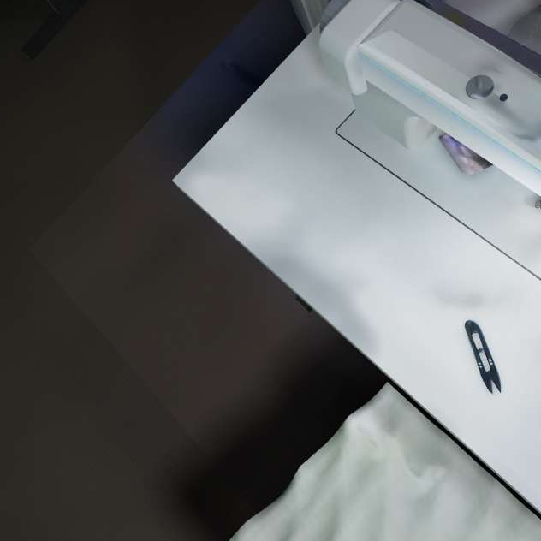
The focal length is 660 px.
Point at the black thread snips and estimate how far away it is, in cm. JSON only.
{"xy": [471, 326], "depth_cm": 98.9}
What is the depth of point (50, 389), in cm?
212.6
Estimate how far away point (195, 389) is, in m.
1.944
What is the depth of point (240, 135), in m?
1.233
